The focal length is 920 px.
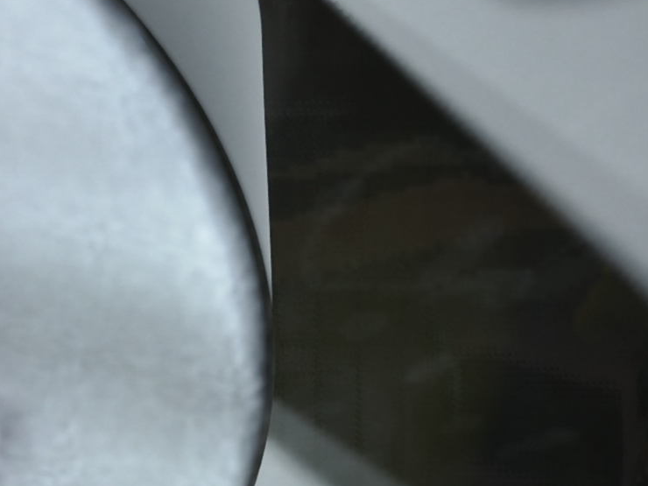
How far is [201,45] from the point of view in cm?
7.5

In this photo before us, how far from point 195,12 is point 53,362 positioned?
0.034m

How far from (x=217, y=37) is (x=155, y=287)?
32mm

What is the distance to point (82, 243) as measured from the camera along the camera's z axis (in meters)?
0.063

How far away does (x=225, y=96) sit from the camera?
0.075 m

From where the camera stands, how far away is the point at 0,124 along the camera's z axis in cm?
6.0

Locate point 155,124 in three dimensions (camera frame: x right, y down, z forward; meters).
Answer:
(-0.011, -0.008, 0.060)

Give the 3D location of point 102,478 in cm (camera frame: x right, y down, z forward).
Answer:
(-1.7, 1.8, 7.1)

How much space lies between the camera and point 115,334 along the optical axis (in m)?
0.066

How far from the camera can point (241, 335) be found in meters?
0.067

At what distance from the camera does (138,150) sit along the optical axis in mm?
61

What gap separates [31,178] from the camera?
0.201 ft

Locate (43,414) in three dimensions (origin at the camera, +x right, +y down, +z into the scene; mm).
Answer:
(-21, 13, 69)

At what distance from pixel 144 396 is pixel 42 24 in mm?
28

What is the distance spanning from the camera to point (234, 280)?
6.5cm
